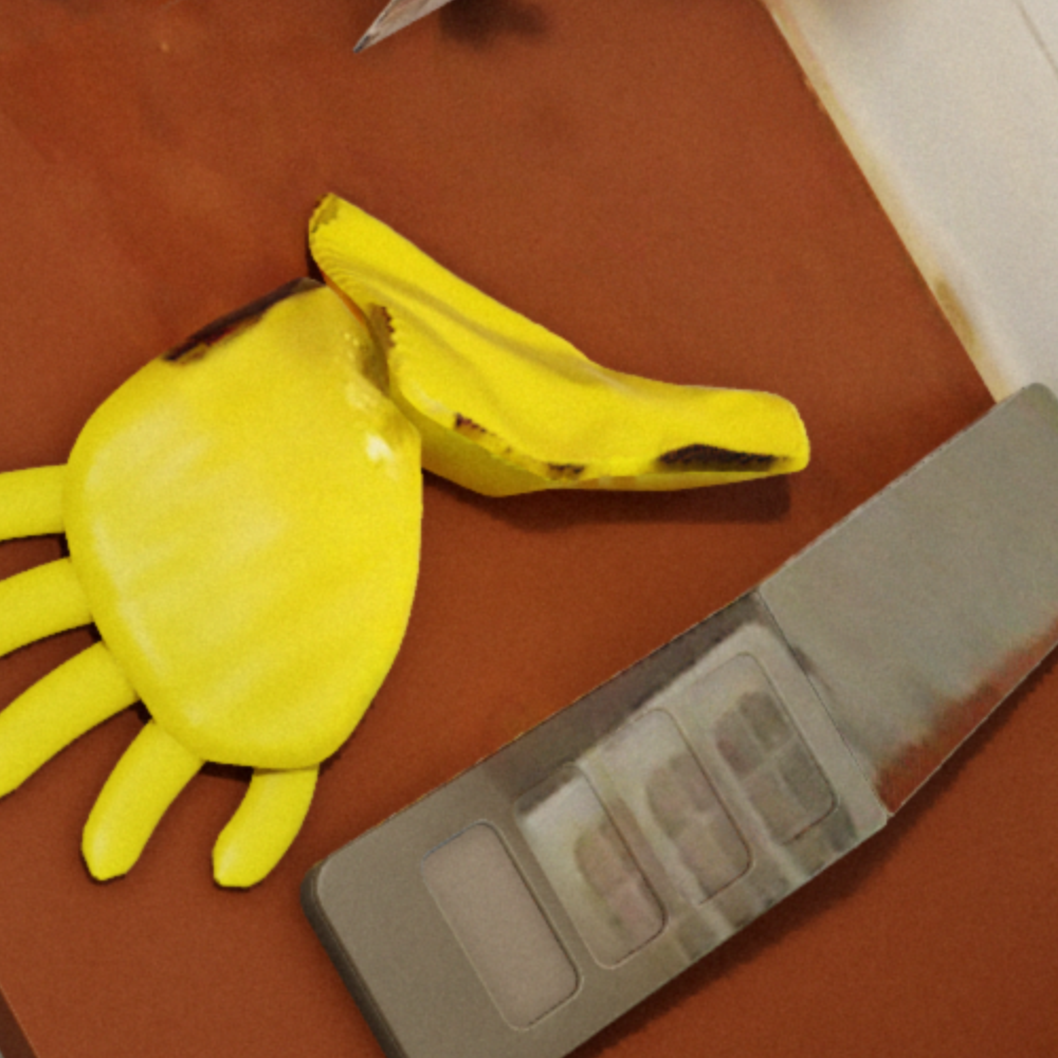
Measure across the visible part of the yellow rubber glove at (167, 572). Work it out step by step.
Physical size ≈ 15.3 cm
Edge pixels: (82, 429), (308, 807)
Size in the image = √((308 − 82)² + (807 − 429)²) = 440 px
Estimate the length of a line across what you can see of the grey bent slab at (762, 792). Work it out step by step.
Physical size ≈ 9.8 cm
Edge pixels: (663, 645), (817, 873)
Size in the image = √((817 − 663)² + (873 − 645)²) = 275 px
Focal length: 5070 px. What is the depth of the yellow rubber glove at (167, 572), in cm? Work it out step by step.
Distance from the camera = focal length × physical size / size in the image = 5070 × 15.3 / 440 = 176.3 cm
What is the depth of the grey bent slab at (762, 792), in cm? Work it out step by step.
Distance from the camera = focal length × physical size / size in the image = 5070 × 9.8 / 275 = 180.7 cm
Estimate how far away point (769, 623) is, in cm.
182.9
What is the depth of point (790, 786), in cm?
182.1
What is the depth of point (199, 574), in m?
1.753
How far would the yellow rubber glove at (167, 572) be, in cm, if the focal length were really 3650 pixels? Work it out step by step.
Distance from the camera = focal length × physical size / size in the image = 3650 × 15.3 / 440 = 126.9 cm
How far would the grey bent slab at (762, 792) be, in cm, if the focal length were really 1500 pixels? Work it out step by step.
Distance from the camera = focal length × physical size / size in the image = 1500 × 9.8 / 275 = 53.5 cm
